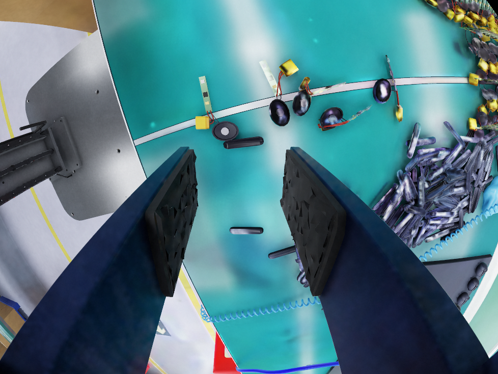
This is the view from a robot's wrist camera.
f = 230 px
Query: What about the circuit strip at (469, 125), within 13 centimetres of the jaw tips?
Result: no
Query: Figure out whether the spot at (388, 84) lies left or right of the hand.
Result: right
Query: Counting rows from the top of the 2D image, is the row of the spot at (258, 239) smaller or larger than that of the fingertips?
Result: larger
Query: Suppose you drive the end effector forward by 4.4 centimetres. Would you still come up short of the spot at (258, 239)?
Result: yes
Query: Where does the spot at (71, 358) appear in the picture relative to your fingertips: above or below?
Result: below
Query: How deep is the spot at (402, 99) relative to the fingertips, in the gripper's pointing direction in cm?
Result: 5.9 centimetres
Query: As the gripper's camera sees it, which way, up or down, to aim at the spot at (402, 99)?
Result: up
